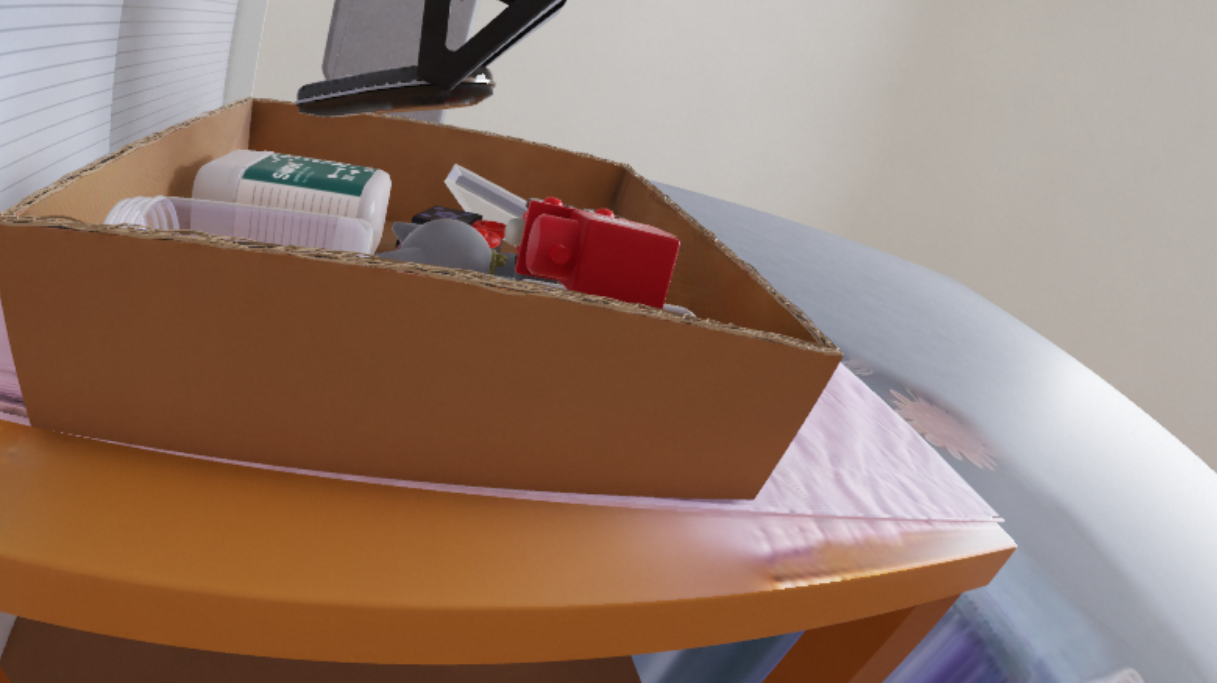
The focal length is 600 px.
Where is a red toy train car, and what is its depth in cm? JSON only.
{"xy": [595, 248], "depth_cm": 19.6}
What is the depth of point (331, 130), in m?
0.329
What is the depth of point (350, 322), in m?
0.142
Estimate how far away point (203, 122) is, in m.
0.242
